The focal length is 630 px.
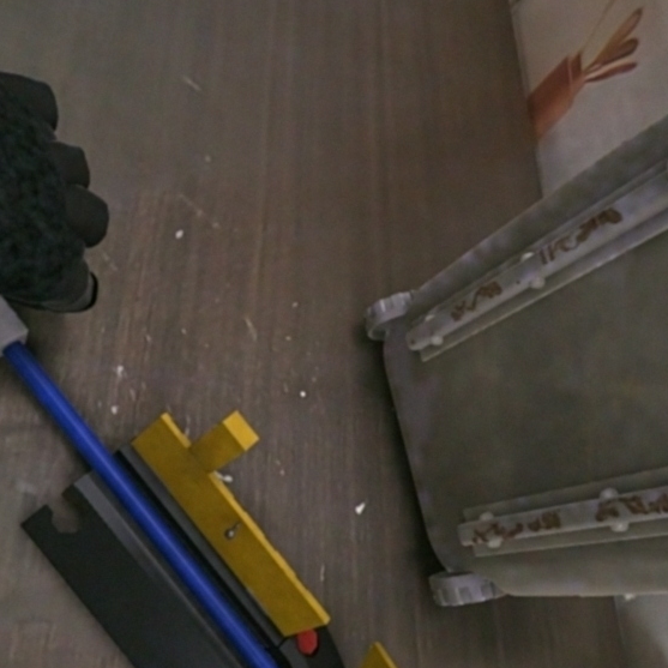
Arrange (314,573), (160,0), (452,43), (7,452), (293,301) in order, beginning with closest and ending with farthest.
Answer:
(7,452), (314,573), (293,301), (160,0), (452,43)

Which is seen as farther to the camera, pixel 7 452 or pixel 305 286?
pixel 305 286

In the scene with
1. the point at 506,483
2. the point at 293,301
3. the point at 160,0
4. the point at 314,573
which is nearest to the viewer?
the point at 506,483

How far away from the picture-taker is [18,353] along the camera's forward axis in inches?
12.19

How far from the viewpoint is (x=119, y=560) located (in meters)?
0.30

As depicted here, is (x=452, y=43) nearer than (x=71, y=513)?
No

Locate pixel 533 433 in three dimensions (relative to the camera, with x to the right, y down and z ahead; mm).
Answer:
(100, 50, 316)

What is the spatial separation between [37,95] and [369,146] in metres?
0.32

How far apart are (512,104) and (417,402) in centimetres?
40.7

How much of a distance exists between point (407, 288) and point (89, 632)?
31.3 centimetres

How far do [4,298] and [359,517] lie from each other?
23.8cm

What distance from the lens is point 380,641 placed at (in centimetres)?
36.5

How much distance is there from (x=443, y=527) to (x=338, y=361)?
126 millimetres

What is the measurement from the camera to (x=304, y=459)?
38.4cm

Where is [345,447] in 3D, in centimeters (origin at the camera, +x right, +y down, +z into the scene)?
(0.8, 7.4, 40.3)

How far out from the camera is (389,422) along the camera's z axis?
1.402 feet

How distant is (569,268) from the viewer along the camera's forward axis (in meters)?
0.29

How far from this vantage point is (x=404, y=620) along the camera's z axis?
0.38 metres

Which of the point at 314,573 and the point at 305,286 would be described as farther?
the point at 305,286

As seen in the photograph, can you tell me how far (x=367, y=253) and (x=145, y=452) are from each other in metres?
0.24

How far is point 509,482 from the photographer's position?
330 mm

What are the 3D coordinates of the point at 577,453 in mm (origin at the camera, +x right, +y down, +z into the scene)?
(114, 56, 294)

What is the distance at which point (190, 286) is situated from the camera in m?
0.39
